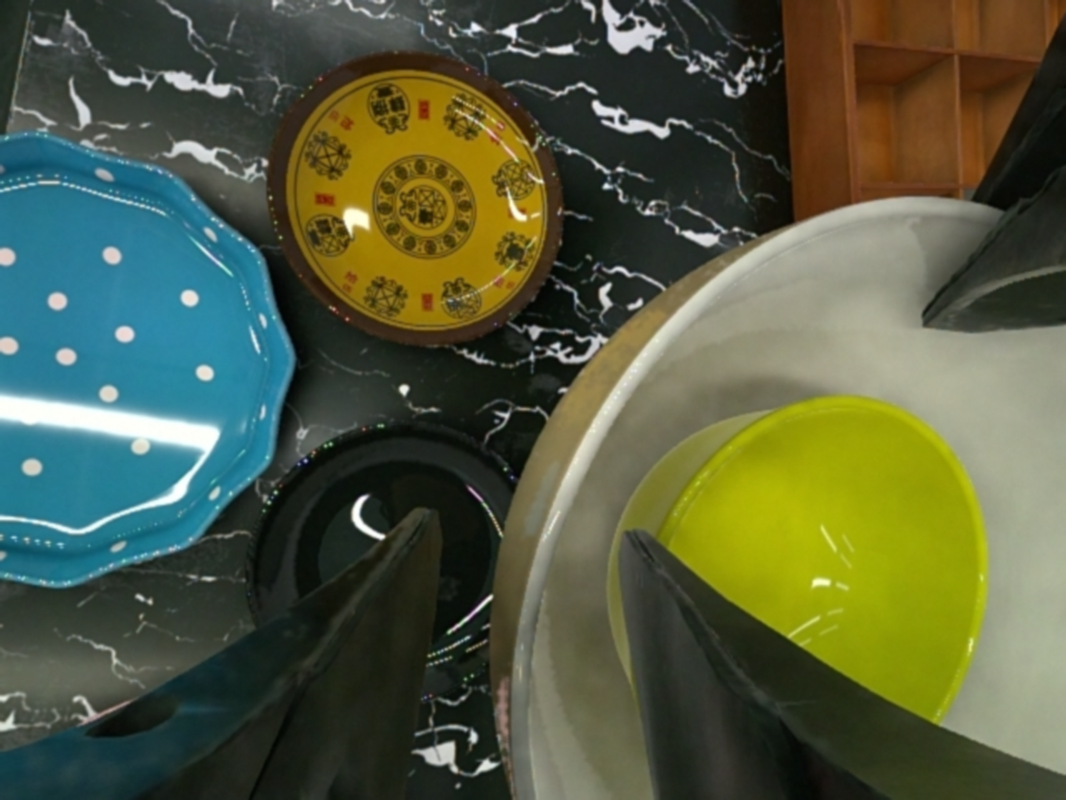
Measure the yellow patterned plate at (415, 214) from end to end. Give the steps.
Actual size ≈ 15.3 cm
Endpoints: (305, 88), (524, 307)
Size in the image = sqrt((524 - 305)^2 + (307 - 88)^2) = 310 px
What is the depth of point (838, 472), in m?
0.19
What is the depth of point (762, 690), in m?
0.06
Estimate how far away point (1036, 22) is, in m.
0.40
